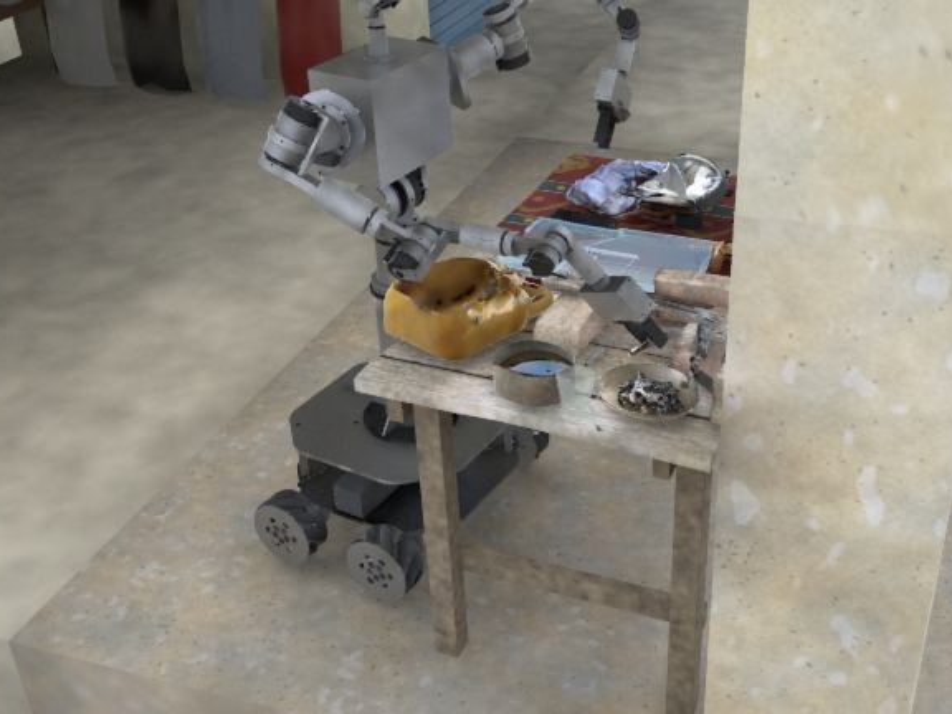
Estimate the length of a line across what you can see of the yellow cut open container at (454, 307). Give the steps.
Actual size: about 29.9 cm
Edge pixels: (395, 337), (518, 277)
Size in pixels = sqrt((518 - 395)^2 + (337 - 277)^2) = 137 px
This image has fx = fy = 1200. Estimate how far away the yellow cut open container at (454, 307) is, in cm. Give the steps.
Depth = focal length * actual size / size in pixels = 1200 * 29.9 / 137 = 261.9 cm
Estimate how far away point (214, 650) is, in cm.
285.3
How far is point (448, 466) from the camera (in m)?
2.571
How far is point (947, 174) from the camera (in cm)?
153.7
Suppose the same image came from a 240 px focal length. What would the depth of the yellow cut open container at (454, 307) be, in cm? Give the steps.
Depth = focal length * actual size / size in pixels = 240 * 29.9 / 137 = 52.4 cm
